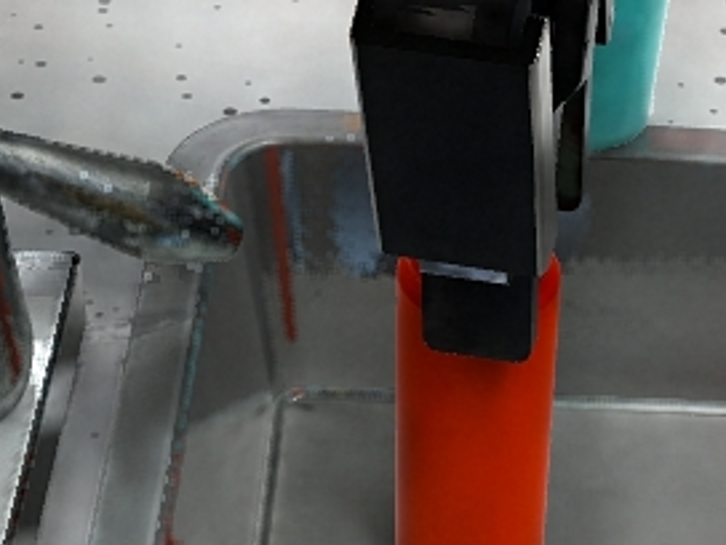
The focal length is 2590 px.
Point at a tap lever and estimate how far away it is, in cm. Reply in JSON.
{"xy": [158, 196], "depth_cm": 51.7}
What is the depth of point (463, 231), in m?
0.458
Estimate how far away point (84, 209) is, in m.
0.514
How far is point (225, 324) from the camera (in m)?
0.564
